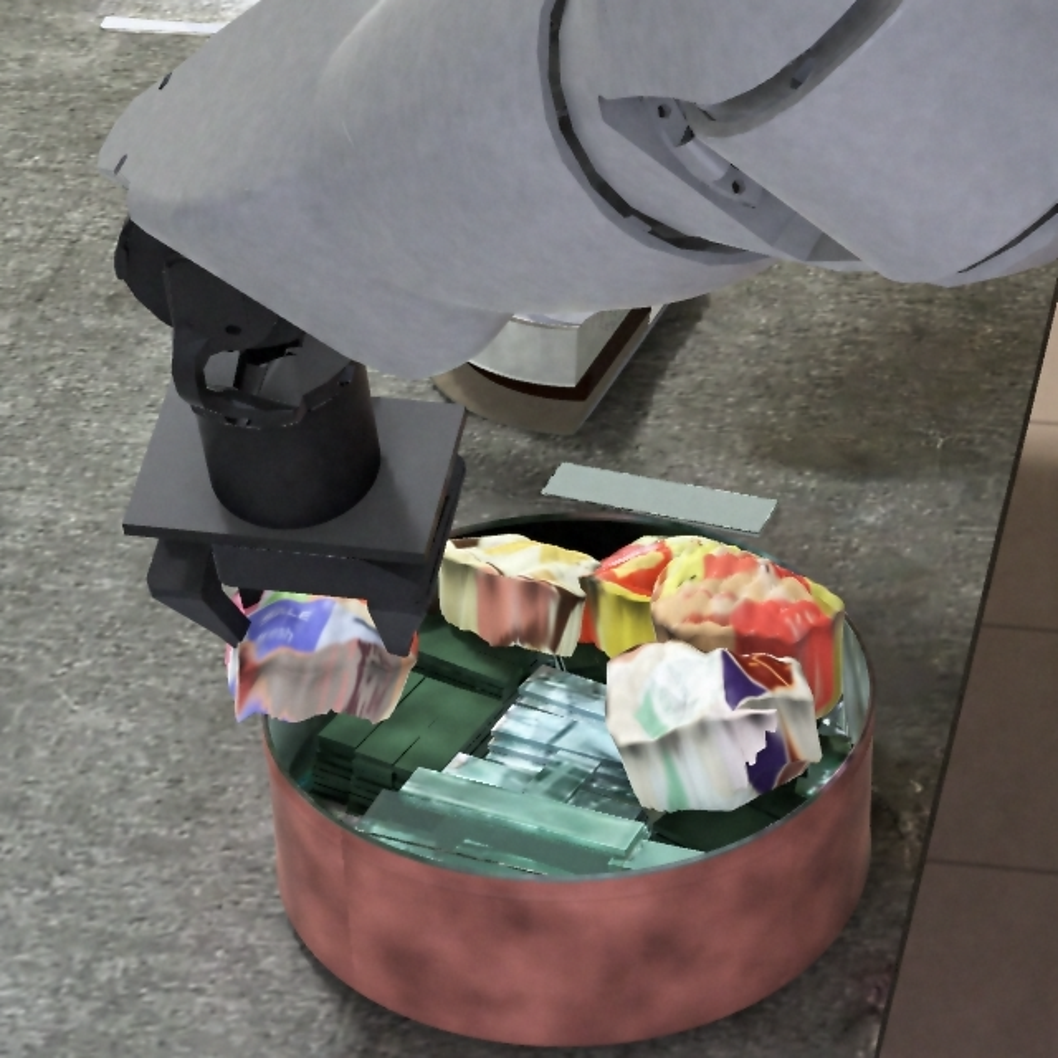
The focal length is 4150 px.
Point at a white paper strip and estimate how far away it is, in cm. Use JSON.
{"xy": [156, 23], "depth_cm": 211.3}
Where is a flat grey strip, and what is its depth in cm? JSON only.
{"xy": [569, 478], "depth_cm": 173.9}
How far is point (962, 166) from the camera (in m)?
0.845
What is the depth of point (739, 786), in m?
1.461
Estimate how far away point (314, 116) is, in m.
1.108
